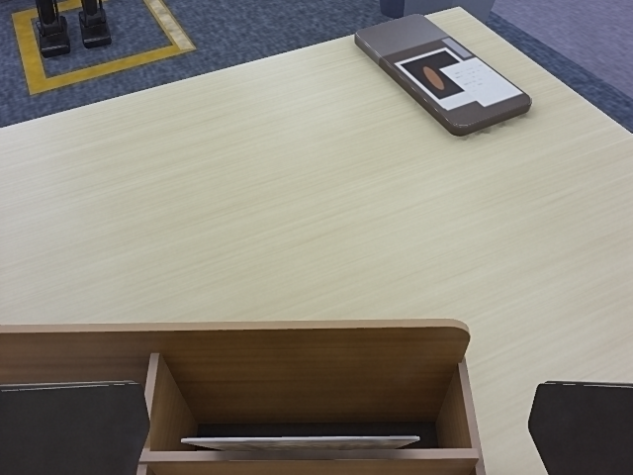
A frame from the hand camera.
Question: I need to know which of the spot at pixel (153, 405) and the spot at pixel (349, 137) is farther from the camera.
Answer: The spot at pixel (349, 137).

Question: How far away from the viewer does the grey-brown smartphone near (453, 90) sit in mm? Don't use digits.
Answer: Four hundred fifteen millimetres.

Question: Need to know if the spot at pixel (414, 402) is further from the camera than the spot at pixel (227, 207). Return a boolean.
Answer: False

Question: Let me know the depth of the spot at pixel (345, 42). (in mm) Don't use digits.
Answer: Four hundred eighty-six millimetres.

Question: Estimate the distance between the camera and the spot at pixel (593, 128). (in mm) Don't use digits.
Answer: Three hundred ninety-six millimetres.

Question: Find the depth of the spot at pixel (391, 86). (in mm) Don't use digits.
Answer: Four hundred thirty-eight millimetres.

